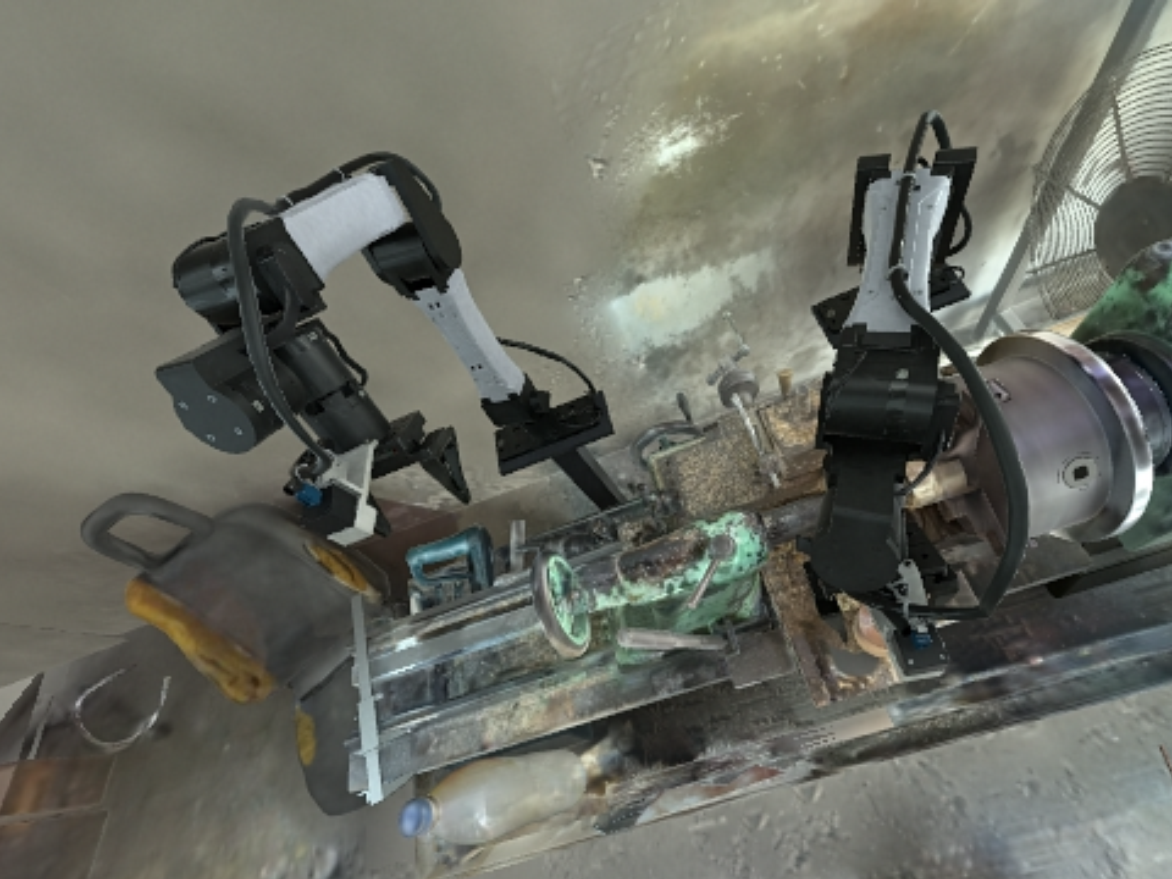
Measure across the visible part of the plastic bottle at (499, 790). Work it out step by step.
Real size ≈ 9.4 cm
Opposite edges: (487, 759), (515, 829)
Size in the image = √((515 − 487)² + (829 − 759)²) = 75 px
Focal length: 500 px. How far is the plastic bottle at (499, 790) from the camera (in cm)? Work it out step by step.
Depth = focal length × real size / size in the image = 500 × 9.4 / 75 = 62.7 cm
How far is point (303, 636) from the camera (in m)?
1.721
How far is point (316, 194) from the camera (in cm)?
47.6
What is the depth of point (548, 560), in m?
0.530
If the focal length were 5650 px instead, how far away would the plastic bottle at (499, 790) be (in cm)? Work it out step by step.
Depth = focal length × real size / size in the image = 5650 × 9.4 / 75 = 708.1 cm
